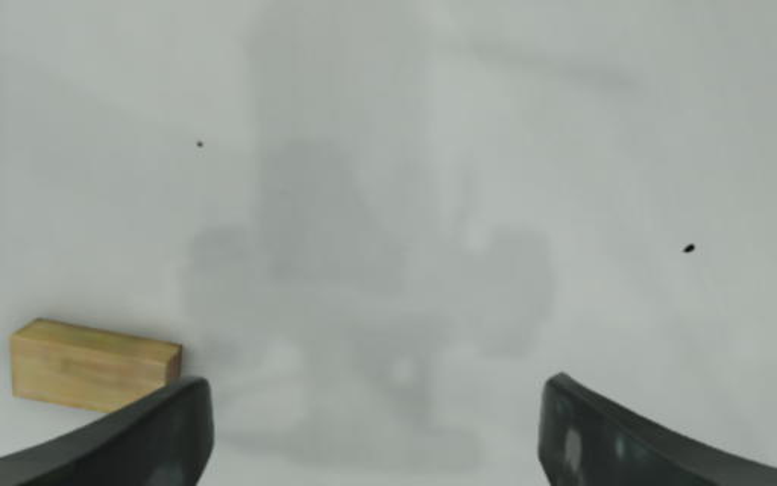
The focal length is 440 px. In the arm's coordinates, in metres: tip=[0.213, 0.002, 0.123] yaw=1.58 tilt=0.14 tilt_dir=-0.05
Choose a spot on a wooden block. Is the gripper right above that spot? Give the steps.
Wooden block: pixel (126, 360)
Going straight down, the gripper lands at: (384, 301)
Gap right in the picture ≈ -0.101 m
Gap up in the picture ≈ -0.019 m
Picture right, in the arm's axes = (cos(yaw), sin(yaw)) = (cos(1.58), sin(1.58)) = (-0.009, 1.000)
Picture up, in the arm's axes = (-sin(yaw), cos(yaw)) = (-1.000, -0.009)
Move = gap right · picture right + gap up · picture up = -0.101 · (-0.009, 1.000) + (-0.019) · (-1.000, -0.009) = (0.020, -0.101) m
Target = tip + move = (0.213, 0.002) + (0.020, -0.101) = (0.233, -0.099) m
Length of the move = √(0.020² + (-0.101)²) = 0.103 m
Lined up (within 0.02 m)? 0.103 ≥ 0.02, so no
